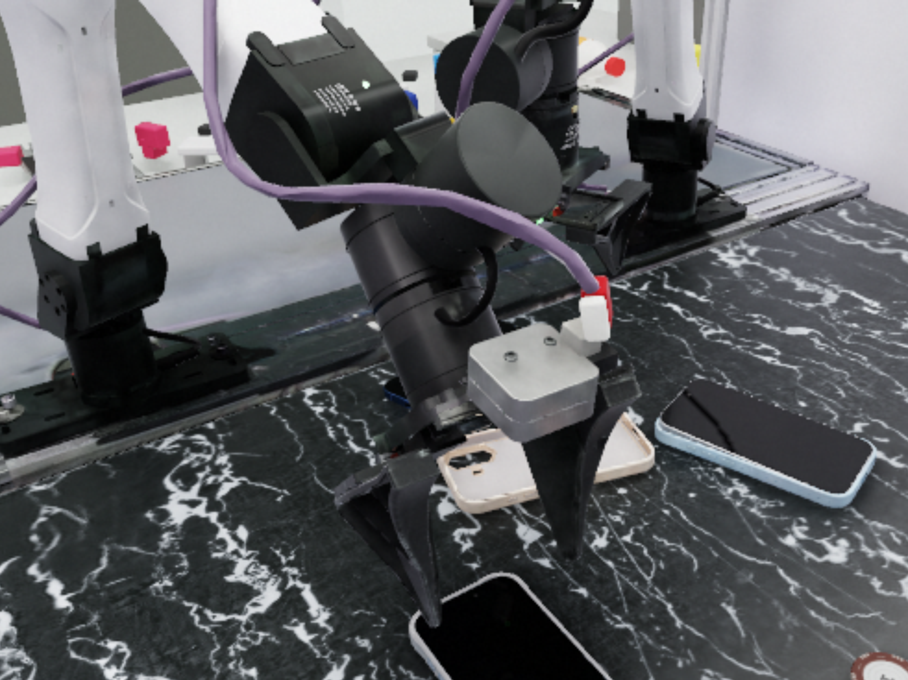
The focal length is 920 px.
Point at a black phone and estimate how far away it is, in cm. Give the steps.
Pixel: (722, 422)
Opposite edges: (673, 400), (861, 471)
Apparent size = sqrt((861 - 673)^2 + (471 - 400)^2) = 201 px
Actual size ≈ 14.5 cm
Distance from the camera = focal length * actual size / apparent size = 920 * 14.5 / 201 = 66.4 cm
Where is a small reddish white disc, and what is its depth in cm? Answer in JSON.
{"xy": [868, 675], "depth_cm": 51.0}
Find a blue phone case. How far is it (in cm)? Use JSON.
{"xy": [703, 453], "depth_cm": 67.7}
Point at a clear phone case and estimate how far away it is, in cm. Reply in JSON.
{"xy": [439, 671], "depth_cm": 50.8}
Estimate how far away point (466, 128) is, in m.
0.396
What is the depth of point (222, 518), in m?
0.636
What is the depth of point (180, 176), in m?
1.209
